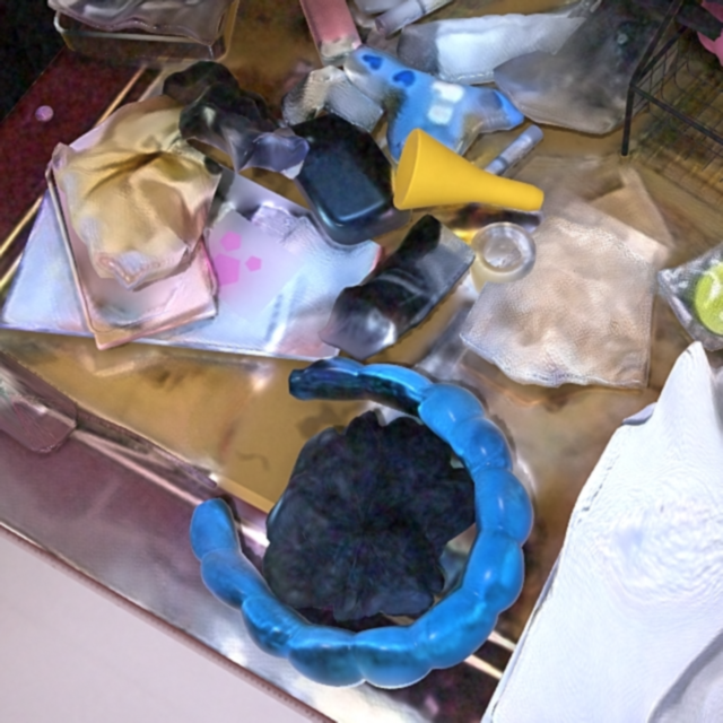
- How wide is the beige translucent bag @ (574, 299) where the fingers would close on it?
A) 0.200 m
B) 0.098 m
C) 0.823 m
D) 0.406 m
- B) 0.098 m
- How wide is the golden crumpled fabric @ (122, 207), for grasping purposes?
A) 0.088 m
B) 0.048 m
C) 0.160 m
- A) 0.088 m
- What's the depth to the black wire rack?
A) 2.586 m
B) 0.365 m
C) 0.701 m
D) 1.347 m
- C) 0.701 m
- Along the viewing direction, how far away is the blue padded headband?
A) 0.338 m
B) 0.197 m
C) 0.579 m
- C) 0.579 m
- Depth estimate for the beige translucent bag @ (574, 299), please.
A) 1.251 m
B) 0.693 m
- B) 0.693 m
